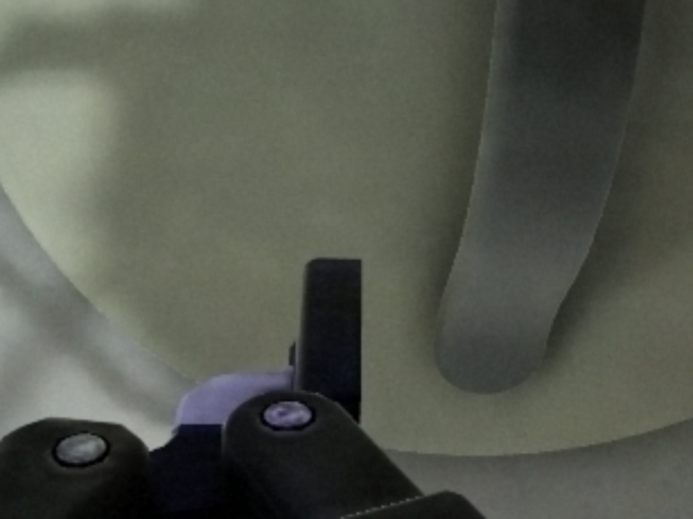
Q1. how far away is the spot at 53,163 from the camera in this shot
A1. ~9.4 inches.

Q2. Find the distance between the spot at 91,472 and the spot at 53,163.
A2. ~5.3 inches.

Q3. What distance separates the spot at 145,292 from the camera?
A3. ~10.0 inches.

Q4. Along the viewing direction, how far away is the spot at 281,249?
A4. ~9.8 inches.

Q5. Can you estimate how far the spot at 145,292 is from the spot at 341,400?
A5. ~5.1 inches.

